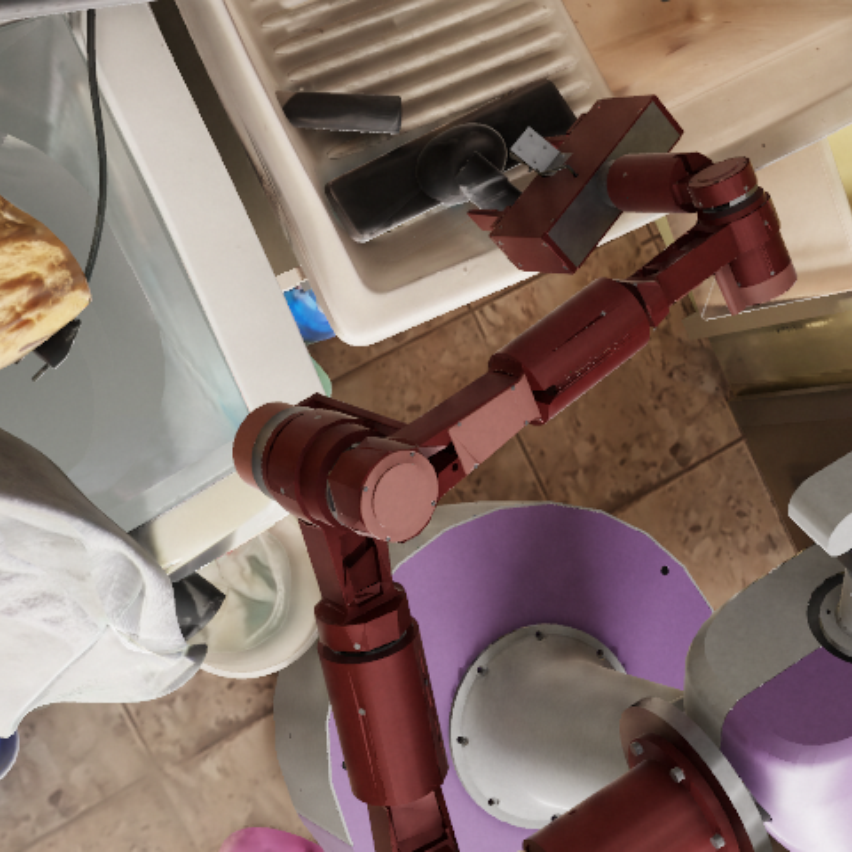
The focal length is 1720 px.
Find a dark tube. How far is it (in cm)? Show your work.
Position in the image: (338, 110)
Edge pixels: (282, 109), (400, 114)
Span in the image = √((400 - 282)² + (114 - 109)²) = 118 px
Actual span ≈ 10.4 cm
Distance from the camera = focal length · actual span / span in the image = 1720 · 10.4 / 118 = 151.6 cm
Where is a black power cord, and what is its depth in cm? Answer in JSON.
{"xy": [103, 149], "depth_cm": 136.0}
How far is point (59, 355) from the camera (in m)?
1.34
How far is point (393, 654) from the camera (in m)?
1.19
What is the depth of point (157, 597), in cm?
141.7
